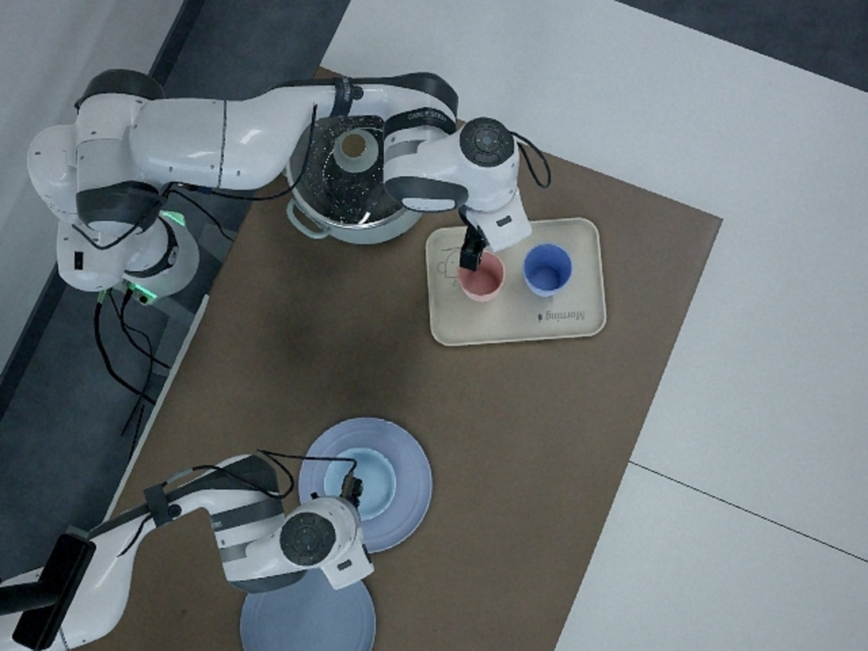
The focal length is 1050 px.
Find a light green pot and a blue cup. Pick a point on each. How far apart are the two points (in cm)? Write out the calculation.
Light green pot: pixel (398, 225), depth ≈ 179.3 cm
Blue cup: pixel (547, 258), depth ≈ 181.3 cm
Difference in the image plane ≈ 26.2 cm
Depth difference = 181.3 - 179.3 = 2.0 cm
Straight-line distance = sqrt(difference in the image plane^2 + depth difference^2) = sqrt(26.2^2 + 2.0^2) = 26.3 cm
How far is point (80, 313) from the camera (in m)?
2.670
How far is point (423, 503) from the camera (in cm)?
178.5
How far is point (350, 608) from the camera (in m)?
1.767
